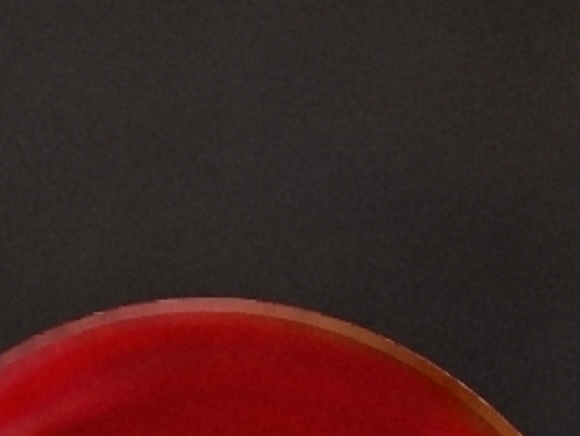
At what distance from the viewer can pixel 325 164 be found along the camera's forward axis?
0.211m

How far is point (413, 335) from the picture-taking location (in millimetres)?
201

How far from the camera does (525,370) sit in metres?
0.199

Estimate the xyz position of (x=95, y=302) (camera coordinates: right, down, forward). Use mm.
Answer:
(-33, 14, 200)

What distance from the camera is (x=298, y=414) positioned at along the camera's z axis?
0.434 feet

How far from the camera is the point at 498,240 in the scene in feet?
0.680

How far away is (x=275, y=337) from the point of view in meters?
0.111

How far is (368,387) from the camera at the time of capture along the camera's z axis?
0.116 m

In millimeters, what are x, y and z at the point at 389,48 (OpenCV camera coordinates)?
(18, -31, 219)

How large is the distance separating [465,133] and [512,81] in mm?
14

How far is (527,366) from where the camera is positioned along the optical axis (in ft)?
0.655

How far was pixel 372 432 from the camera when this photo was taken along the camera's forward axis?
5.00 inches

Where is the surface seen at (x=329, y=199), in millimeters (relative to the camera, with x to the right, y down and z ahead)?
(7, -3, 208)

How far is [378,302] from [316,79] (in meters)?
0.043
